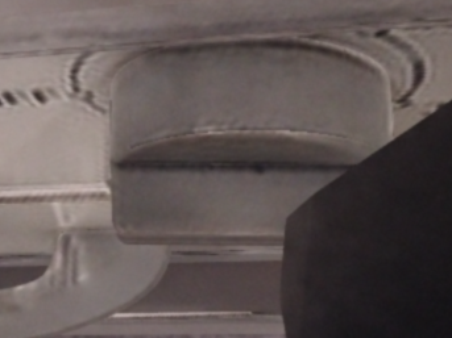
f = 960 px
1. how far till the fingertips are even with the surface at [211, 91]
Roughly 2.1 centimeters
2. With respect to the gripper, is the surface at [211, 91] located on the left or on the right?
Right
